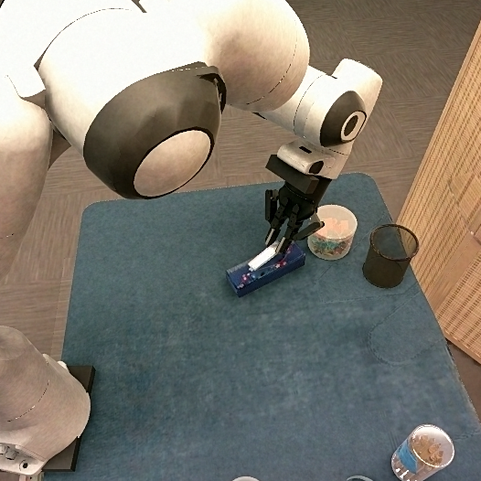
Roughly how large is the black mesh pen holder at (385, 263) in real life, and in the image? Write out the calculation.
Real size ≈ 13.0 cm
Opposite edges: (373, 285), (402, 225)
Size in the image = √((402 - 373)² + (285 - 225)²) = 67 px
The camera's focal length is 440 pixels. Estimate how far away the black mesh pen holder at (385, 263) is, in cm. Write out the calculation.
Depth = focal length × real size / size in the image = 440 × 13.0 / 67 = 85.4 cm
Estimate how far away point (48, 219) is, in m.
2.047
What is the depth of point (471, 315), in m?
1.429
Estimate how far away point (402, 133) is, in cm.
233.6
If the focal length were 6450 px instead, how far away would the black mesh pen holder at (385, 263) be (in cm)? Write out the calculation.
Depth = focal length × real size / size in the image = 6450 × 13.0 / 67 = 1251.5 cm
